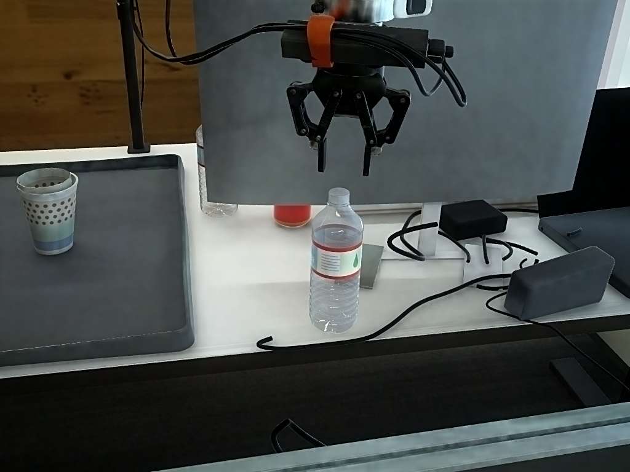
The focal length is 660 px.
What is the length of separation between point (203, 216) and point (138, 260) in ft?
0.58

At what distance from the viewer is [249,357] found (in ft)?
2.76

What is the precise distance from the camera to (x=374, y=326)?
891 mm

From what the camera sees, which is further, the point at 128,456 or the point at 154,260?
the point at 128,456

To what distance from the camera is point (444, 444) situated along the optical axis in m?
0.88

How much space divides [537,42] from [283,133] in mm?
368

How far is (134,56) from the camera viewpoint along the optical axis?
1338 mm

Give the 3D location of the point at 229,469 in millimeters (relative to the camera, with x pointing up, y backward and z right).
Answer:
(-297, -836, -109)

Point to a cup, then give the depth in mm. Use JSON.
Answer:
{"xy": [48, 197], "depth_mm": 969}

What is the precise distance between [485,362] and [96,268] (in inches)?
52.95

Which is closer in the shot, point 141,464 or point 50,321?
point 50,321

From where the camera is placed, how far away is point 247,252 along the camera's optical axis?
105.7 cm

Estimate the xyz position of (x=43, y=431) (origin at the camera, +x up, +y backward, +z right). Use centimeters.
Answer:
(-50.5, -169.5, -70.2)

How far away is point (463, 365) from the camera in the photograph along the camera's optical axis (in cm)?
197.1

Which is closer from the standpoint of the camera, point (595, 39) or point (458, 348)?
point (595, 39)

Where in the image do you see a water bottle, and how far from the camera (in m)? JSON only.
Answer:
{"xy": [345, 234], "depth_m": 0.796}

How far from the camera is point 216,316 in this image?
90.2 cm

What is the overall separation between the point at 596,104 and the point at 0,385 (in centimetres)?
105.3

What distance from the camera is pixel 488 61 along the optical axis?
0.89m
